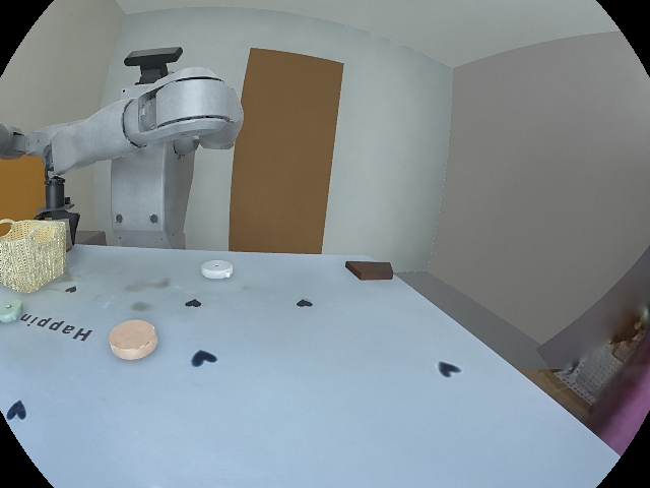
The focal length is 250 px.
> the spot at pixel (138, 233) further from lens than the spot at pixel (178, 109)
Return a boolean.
true
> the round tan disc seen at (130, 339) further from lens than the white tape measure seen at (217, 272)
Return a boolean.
false
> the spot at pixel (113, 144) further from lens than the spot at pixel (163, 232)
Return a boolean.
false
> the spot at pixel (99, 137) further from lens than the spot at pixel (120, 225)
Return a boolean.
false
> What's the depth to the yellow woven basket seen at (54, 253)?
24.7 centimeters
